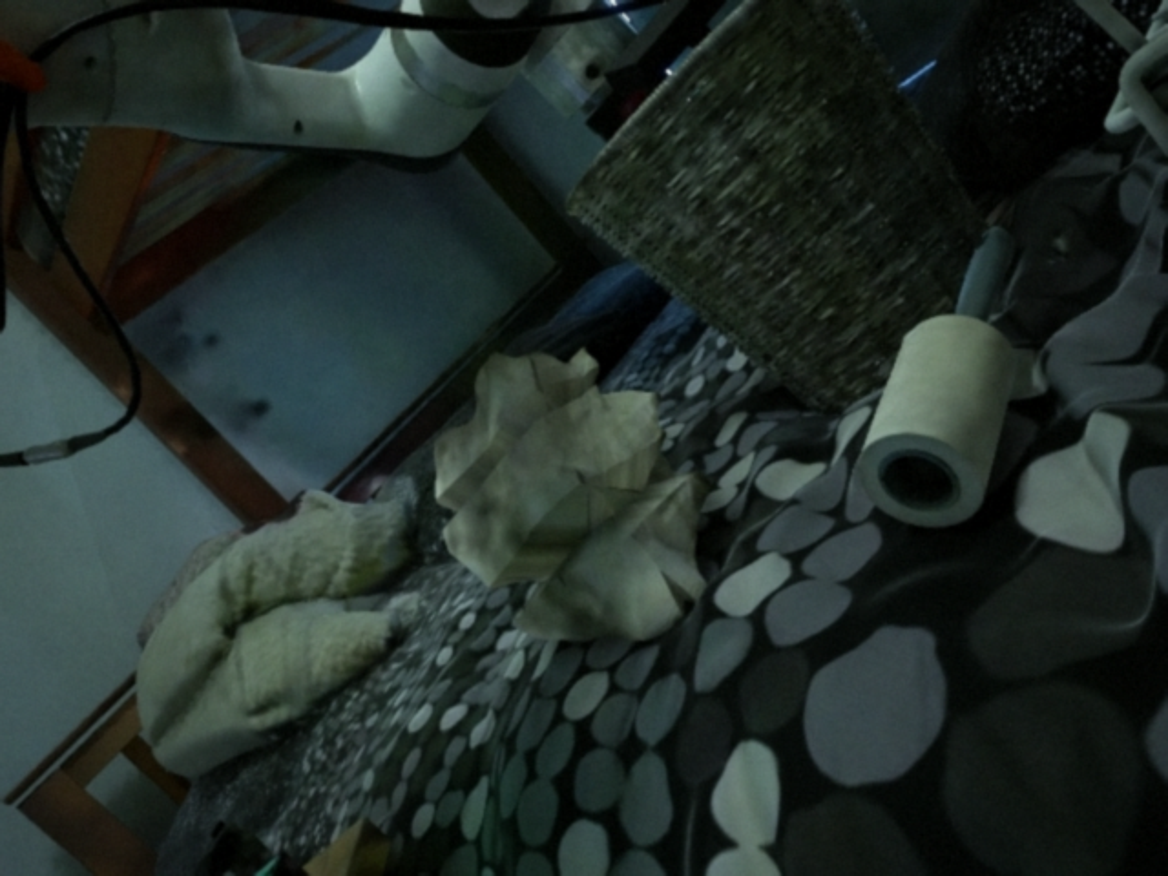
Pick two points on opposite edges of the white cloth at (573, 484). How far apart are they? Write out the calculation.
Real span ≈ 20.8 cm
Endpoints: (573, 356), (573, 640)
Span in the image = 640 − 356 = 284 px
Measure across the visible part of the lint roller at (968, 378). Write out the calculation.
Real span ≈ 5.9 cm
Endpoints: (896, 360), (1010, 389)
Span in the image = √((1010 − 896)² + (389 − 360)²) = 118 px
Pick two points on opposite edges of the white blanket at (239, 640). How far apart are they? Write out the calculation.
Real span ≈ 42.5 cm
Endpoints: (136, 693), (416, 551)
Span in the image = √((416 − 136)² + (693 − 551)²) = 314 px
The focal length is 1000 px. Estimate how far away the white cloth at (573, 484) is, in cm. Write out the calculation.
Distance = focal length × real span / span in the image = 1000 × 20.8 / 284 = 73.2 cm
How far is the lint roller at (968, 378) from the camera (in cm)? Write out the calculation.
Distance = focal length × real span / span in the image = 1000 × 5.9 / 118 = 50.0 cm
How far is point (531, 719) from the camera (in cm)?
69.1
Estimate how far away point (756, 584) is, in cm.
59.5
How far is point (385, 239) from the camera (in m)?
2.280
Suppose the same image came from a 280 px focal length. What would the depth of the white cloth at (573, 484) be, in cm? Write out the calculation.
Distance = focal length × real span / span in the image = 280 × 20.8 / 284 = 20.5 cm
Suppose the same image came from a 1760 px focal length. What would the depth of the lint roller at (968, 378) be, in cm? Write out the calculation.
Distance = focal length × real span / span in the image = 1760 × 5.9 / 118 = 88.0 cm
